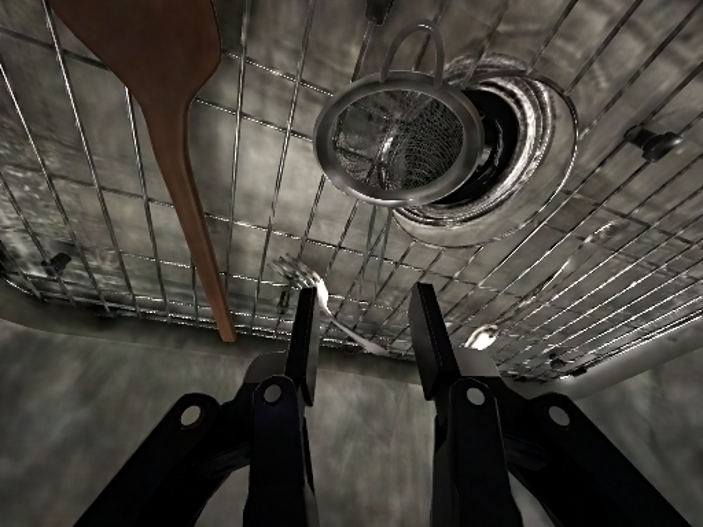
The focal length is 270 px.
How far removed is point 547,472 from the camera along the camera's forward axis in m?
0.08

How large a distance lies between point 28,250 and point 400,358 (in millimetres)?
388

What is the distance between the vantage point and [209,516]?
0.22 m

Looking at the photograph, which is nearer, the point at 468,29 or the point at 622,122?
the point at 468,29

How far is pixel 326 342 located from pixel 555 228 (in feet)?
0.86

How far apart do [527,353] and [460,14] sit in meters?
0.40

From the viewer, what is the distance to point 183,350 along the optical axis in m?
0.29

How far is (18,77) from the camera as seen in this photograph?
0.16 m

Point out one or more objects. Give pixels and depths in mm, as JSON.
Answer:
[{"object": "sink bottom grid", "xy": [658, 147], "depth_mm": 163}, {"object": "metal strainer", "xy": [463, 110], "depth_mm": 105}, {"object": "brown wooden spoon", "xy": [159, 76], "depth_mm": 129}, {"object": "fork", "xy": [356, 336], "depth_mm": 291}]

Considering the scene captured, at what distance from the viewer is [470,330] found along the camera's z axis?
0.34m

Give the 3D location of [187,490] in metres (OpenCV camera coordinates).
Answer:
(-0.044, 0.062, 0.074)

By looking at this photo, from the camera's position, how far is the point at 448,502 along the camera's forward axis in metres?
0.06

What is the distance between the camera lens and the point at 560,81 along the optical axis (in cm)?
16.2

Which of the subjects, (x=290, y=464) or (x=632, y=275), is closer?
(x=290, y=464)

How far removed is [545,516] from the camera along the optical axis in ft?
1.03

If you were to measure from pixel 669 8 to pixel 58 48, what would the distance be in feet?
0.97

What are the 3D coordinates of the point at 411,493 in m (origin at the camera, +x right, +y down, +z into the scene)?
(0.062, 0.238, 0.282)

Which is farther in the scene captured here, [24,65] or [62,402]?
[62,402]
